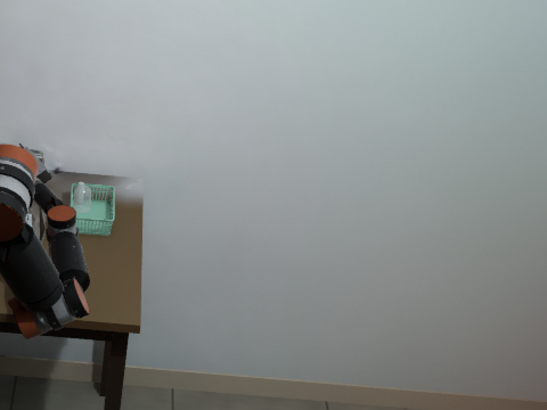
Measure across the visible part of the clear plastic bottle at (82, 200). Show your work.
Real span ≈ 8.0 cm
Opposite edges: (82, 184), (82, 212)
Span in pixels = 212 − 184 = 28 px
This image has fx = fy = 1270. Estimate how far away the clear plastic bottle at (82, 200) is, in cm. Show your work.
Depth = focal length × real span ÷ span in pixels = 1270 × 8.0 ÷ 28 = 362.9 cm
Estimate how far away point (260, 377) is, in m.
4.071
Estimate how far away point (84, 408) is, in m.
3.943
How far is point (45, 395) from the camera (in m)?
3.975
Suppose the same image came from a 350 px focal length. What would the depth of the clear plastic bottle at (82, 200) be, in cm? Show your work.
Depth = focal length × real span ÷ span in pixels = 350 × 8.0 ÷ 28 = 100.0 cm
